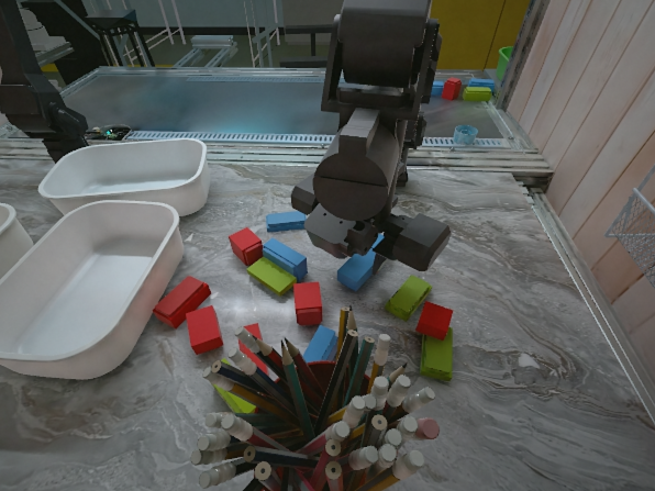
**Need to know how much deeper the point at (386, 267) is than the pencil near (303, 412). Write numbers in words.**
Twenty-five centimetres.

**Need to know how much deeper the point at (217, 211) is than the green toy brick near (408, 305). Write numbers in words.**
Sixteen centimetres.

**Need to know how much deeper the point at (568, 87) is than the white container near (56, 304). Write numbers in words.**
Twenty-one centimetres.

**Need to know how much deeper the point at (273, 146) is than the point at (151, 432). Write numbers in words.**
Forty-three centimetres.

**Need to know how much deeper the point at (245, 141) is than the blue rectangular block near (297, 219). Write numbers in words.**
Twenty-two centimetres.

